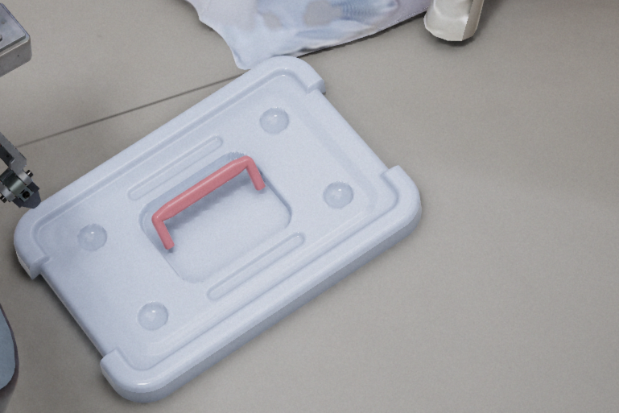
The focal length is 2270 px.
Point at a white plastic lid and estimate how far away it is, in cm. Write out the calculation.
Pixel: (239, 162)
Edges: (74, 318), (355, 132)
Span in pixels = √((355 - 74)² + (318 - 132)²) = 337 px
Actual span ≈ 26.8 cm
Depth = focal length × actual span / span in pixels = 2270 × 26.8 / 337 = 180.5 cm
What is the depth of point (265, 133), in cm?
180.2
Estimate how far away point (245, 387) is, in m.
1.711
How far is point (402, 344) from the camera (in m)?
1.715
